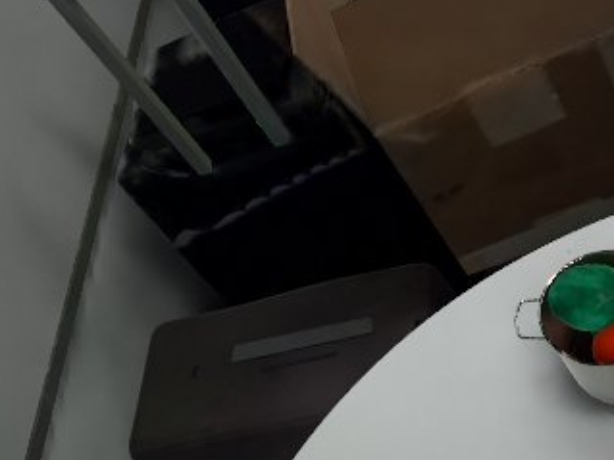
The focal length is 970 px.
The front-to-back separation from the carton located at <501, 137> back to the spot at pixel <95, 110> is 0.56 meters.
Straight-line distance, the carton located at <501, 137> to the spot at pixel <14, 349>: 0.67 meters.
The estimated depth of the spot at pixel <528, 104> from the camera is 0.94 meters.
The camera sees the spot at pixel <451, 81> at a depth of 0.92 meters.
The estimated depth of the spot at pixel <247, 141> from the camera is 1.34 meters.
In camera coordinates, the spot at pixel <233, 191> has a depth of 1.38 meters.
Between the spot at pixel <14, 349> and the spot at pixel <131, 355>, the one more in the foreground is the spot at pixel <14, 349>.
